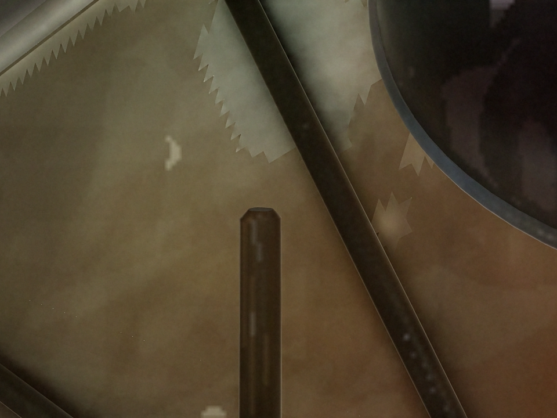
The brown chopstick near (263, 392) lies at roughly 101 millimetres from the camera.
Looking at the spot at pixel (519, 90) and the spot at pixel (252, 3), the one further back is the spot at pixel (252, 3).
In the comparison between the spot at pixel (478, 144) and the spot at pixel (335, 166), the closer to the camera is the spot at pixel (478, 144).
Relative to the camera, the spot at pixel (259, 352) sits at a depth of 101 millimetres.
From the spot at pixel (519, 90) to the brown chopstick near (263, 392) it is 50 millimetres.
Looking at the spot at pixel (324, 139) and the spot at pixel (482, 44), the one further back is the spot at pixel (324, 139).
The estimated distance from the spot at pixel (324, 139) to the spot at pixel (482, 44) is 82 millimetres.
